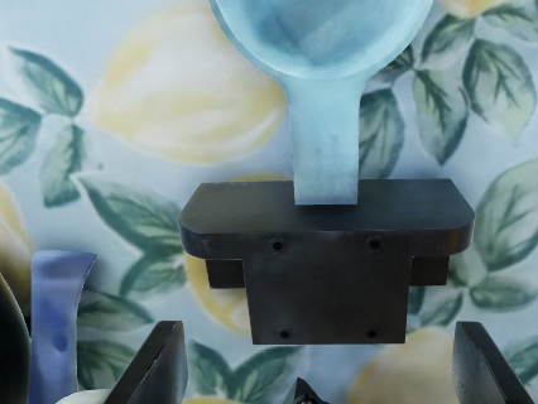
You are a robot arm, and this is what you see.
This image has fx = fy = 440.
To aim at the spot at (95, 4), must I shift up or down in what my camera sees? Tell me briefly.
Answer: Needs to go up.
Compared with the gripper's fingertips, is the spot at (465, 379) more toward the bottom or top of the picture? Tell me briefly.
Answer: The spot at (465, 379) is nearer the bottom of the picture than the gripper's fingertips.
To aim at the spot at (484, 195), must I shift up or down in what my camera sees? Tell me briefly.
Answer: Needs to go up.
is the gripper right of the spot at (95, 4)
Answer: yes
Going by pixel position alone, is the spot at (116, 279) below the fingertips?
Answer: No.
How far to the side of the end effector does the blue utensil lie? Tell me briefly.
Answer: For the blue utensil: 10.7 cm to the left.
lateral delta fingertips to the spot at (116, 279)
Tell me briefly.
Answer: 9.2 cm to the left.
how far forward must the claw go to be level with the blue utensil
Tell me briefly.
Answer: Still 3.4 cm.
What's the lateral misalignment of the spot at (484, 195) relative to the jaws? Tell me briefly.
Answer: My estimate is 6.8 cm to the right.
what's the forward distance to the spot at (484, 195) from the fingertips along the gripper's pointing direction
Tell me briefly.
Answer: Around 5.4 cm forward.
